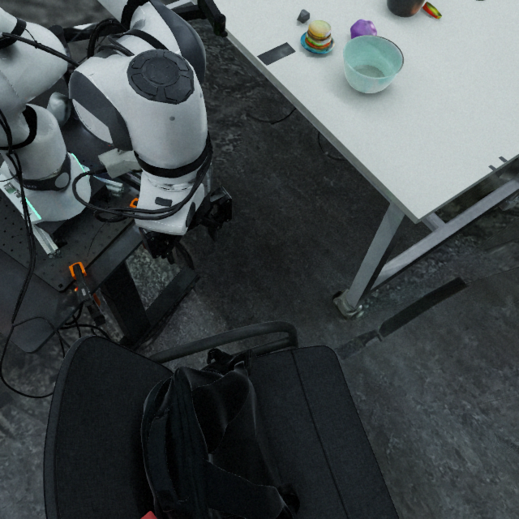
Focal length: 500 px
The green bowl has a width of 15.5 cm.
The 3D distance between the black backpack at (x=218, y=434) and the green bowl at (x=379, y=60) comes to 107.0 cm.
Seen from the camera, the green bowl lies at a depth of 139.1 cm.
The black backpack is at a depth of 92.9 cm.
